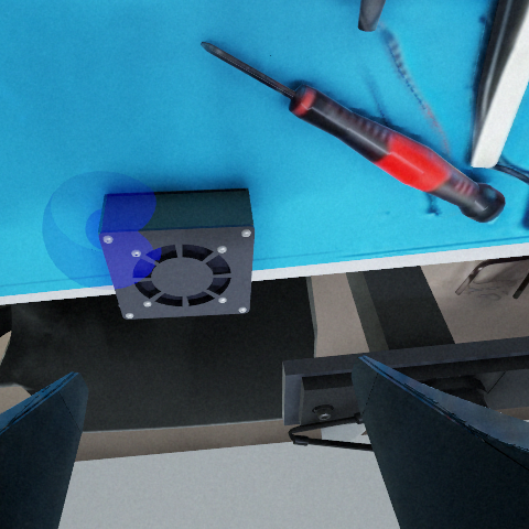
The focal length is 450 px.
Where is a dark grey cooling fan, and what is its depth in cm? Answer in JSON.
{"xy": [153, 245], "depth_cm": 18.7}
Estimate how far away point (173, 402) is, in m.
1.136
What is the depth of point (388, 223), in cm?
22.1
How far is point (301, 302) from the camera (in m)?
0.864
